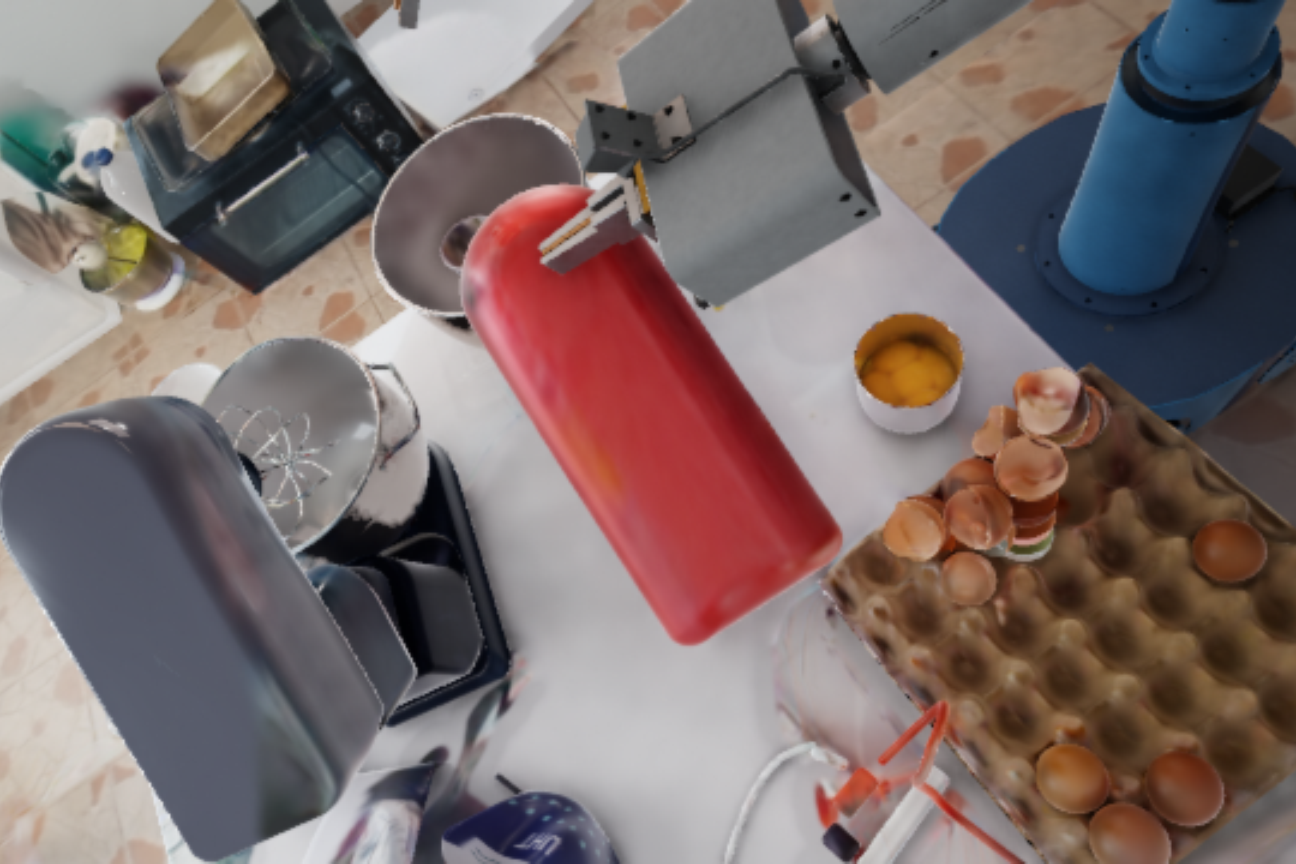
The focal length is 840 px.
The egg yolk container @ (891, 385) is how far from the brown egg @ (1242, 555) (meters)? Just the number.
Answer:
0.295
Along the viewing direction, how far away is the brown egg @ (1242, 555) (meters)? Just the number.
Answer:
0.580
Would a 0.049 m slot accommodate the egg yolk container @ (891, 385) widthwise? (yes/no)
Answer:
no
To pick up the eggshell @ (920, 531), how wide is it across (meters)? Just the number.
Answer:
0.043
